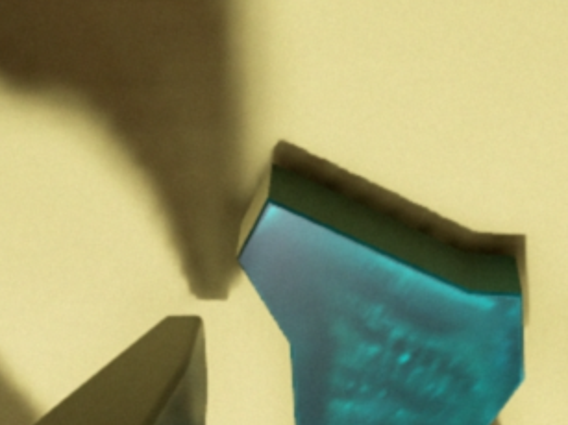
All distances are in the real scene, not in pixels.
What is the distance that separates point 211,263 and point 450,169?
30 millimetres

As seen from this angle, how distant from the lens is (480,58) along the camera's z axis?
0.096 metres

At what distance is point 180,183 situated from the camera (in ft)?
0.353

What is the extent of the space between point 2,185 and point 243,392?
0.042 metres

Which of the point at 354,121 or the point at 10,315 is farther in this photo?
the point at 10,315

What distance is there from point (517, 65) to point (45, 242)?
0.057 meters

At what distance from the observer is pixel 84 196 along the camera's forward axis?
0.360ft

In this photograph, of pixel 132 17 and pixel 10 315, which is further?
pixel 10 315

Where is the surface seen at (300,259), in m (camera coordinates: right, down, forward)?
(0.002, 0.005, 0.104)

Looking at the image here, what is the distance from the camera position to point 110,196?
0.109 meters

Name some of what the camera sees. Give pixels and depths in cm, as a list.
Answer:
- teal ribbed block (346, 300): 10.8 cm

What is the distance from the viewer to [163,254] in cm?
11.4

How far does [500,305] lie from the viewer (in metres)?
0.107

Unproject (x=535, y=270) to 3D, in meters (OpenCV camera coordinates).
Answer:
(0.029, 0.007, 0.112)

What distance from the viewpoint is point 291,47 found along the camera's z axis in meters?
0.096

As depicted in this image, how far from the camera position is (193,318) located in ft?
0.349
